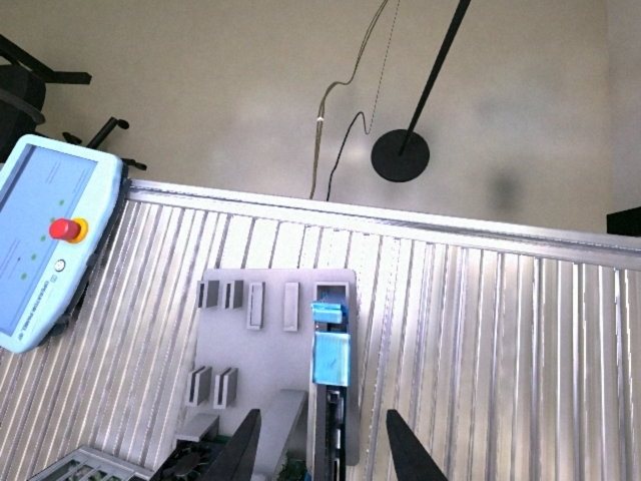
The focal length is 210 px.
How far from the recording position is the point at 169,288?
0.994 feet

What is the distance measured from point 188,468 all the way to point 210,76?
1865 mm

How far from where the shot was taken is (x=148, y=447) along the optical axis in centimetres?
28.2

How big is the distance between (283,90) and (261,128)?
281 mm

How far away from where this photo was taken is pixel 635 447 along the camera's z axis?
0.208 metres

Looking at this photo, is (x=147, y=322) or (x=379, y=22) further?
(x=379, y=22)

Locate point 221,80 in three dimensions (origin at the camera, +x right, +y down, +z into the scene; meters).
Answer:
(-0.647, -1.048, 1.368)

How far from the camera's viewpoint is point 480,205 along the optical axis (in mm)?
1026

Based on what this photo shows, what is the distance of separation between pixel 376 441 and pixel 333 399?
0.212m

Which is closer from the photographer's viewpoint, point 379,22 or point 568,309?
point 568,309

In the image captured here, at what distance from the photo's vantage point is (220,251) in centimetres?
31.3

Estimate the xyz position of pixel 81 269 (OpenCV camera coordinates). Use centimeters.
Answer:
(-33.8, 4.0, 29.5)

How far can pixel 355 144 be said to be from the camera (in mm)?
1168

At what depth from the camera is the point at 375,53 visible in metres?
1.248

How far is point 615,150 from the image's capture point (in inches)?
38.35

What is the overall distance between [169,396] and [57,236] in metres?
0.257

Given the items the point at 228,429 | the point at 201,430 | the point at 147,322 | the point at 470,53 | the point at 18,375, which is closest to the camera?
the point at 201,430
